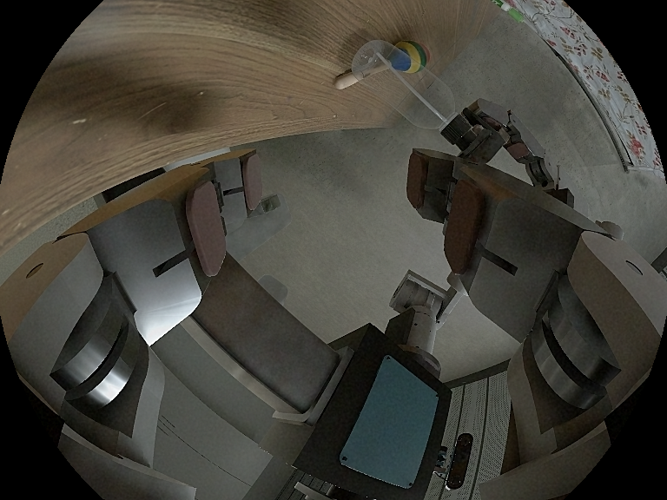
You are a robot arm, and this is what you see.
- the black spray nozzle at pixel x=485, y=138 distance from lens (metres): 0.185
- shallower of the spot at pixel x=366, y=369 and the spot at pixel x=202, y=186: spot at pixel x=202, y=186
- estimated depth of the clear bottle at pixel x=377, y=62 (metres): 0.178
- depth of the spot at pixel x=467, y=183 (metres): 0.062
- farther of the spot at pixel x=476, y=375 and the spot at pixel x=238, y=99: spot at pixel x=476, y=375
